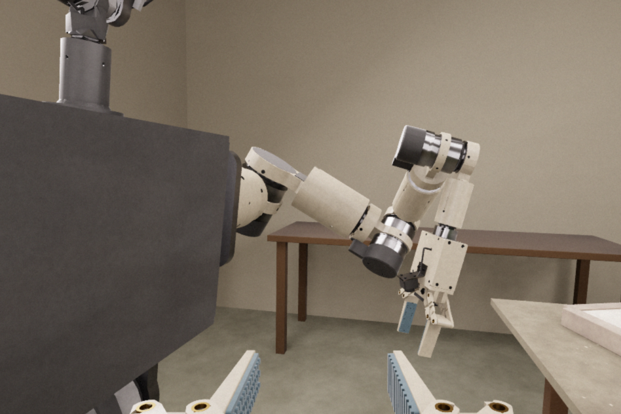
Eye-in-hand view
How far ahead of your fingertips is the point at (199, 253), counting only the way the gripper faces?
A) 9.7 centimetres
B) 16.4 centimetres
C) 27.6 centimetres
C)
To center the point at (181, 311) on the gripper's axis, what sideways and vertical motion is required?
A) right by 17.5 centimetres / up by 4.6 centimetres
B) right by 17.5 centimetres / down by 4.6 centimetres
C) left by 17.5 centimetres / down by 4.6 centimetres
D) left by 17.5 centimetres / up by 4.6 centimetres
C)
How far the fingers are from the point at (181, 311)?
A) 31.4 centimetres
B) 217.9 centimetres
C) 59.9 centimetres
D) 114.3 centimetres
A)
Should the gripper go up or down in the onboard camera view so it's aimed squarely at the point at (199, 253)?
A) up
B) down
A)
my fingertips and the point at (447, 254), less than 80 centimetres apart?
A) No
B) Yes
B)
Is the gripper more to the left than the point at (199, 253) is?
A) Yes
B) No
B)
